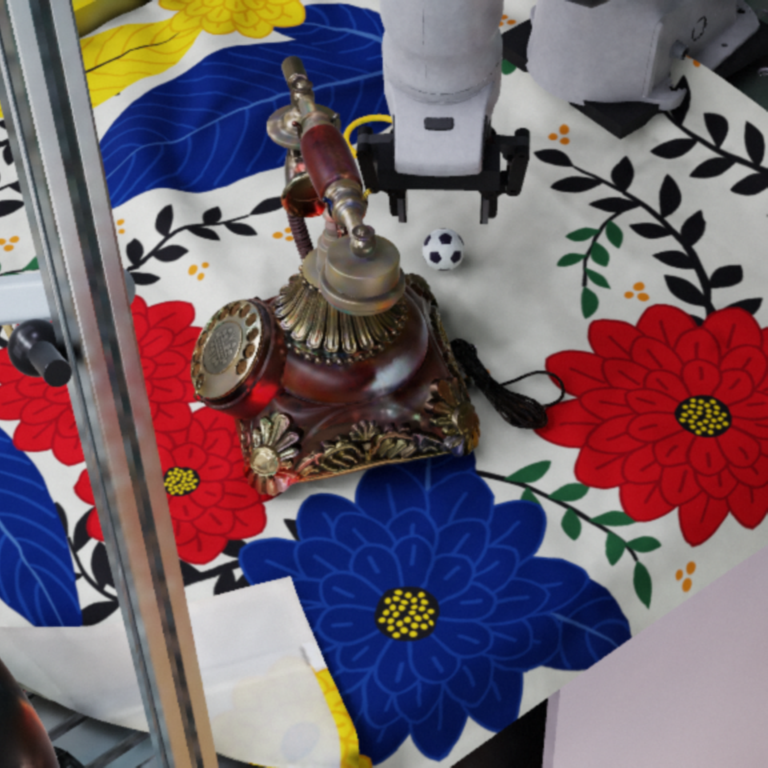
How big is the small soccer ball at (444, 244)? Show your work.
True span ≈ 3.6 cm
Endpoints: (444, 228), (444, 270)
Span in pixels = 270 - 228 = 42 px
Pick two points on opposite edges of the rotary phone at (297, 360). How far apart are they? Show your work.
True span ≈ 21.7 cm
Endpoints: (193, 398), (437, 310)
Span in pixels = √((437 - 193)² + (398 - 310)²) = 259 px
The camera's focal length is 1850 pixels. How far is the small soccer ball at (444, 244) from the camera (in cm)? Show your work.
Distance from the camera = focal length × true span / span in pixels = 1850 × 3.6 / 42 = 158.6 cm
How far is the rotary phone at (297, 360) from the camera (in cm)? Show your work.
Distance from the camera = focal length × true span / span in pixels = 1850 × 21.7 / 259 = 155.0 cm
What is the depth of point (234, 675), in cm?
131.2
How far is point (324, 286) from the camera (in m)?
1.26
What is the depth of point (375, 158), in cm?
146.8
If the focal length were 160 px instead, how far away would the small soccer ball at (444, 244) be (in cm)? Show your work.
Distance from the camera = focal length × true span / span in pixels = 160 × 3.6 / 42 = 13.7 cm
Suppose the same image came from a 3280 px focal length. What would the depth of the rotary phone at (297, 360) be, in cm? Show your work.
Distance from the camera = focal length × true span / span in pixels = 3280 × 21.7 / 259 = 274.8 cm
